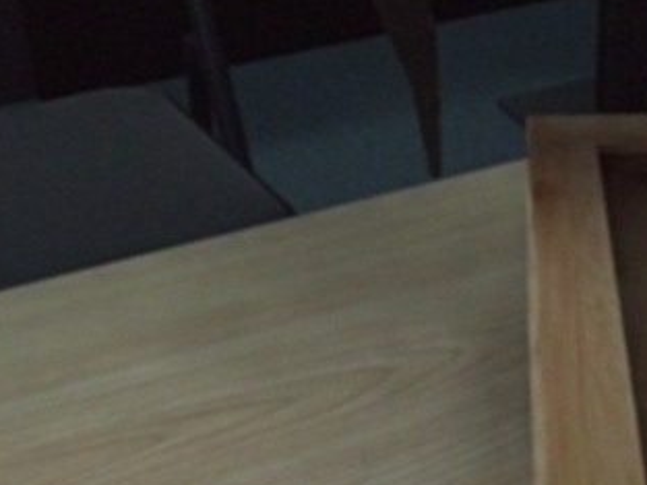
> Is the spot at (9, 320) at a shallower depth than the spot at (337, 89)?
Yep.
> What is the depth value of the spot at (112, 362) in m? Reply in plain English.
The spot at (112, 362) is at a depth of 0.5 m.
> What depth does the camera see the spot at (164, 7) at in m? Reply in plain English.
Looking through the camera, the spot at (164, 7) is about 1.8 m away.
> If I drew a straight line from the spot at (337, 89) to the spot at (269, 128), how long would it be in m? Reply in plain English.
Straight-line distance, the spot at (337, 89) to the spot at (269, 128): 0.2 m.
> What's the distance from my viewpoint to the spot at (269, 128) in m? Reply in plain English.
The spot at (269, 128) is at a depth of 2.1 m.
> Depth reading at the spot at (635, 85) in m? Reply in plain English.
The range from the camera to the spot at (635, 85) is 1.9 m.
> Looking at this photo, what's the depth of the spot at (193, 409) in m? Reply in plain English.
From the viewpoint of this photo, the spot at (193, 409) is 0.5 m away.
